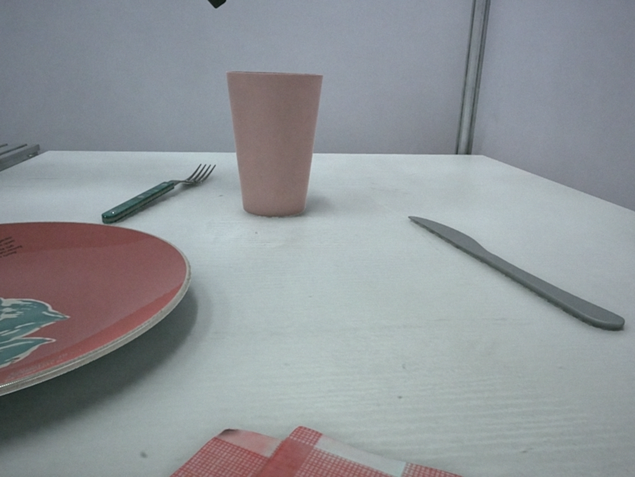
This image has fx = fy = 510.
i need the depth for the pink cup at (275,133)
Report lengths in mm.

It's 438 mm away.

The fork at (157,190) closer than the grey table knife at (534,283)? Answer yes or no.

no

Compute the norm of the vector from point (152,404) to the grey table knife at (534,283). Report lengths in mm.

Around 242 mm, point to point.

Give me the depth of point (362,156). Report lengths in mm.

It's 828 mm away.

Along the viewing direction, how far away is point (115,250) (mm)?

Depth: 333 mm.

point (270,195) or point (523,363) nearer to camera

Point (523,363) is nearer the lens.

